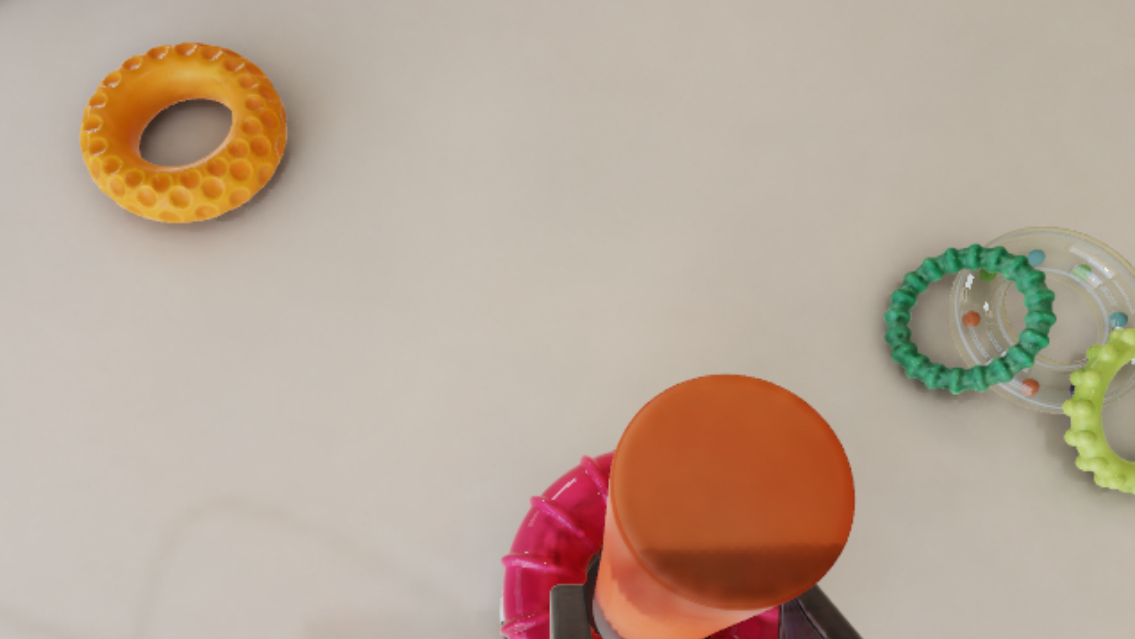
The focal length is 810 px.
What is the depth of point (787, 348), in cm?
35.0
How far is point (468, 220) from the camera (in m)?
0.367
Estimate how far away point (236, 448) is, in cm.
33.5
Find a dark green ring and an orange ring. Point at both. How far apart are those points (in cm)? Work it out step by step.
Dark green ring: pixel (994, 368), depth ~ 32.1 cm
Orange ring: pixel (102, 138), depth ~ 34.9 cm
Offset in the image plane ~ 38.2 cm
Depth offset = 34.9 - 32.1 = 2.8 cm
Straight-line distance = sqrt(offset in the image plane**2 + depth offset**2) = sqrt(38.2**2 + 2.8**2) = 38.3 cm
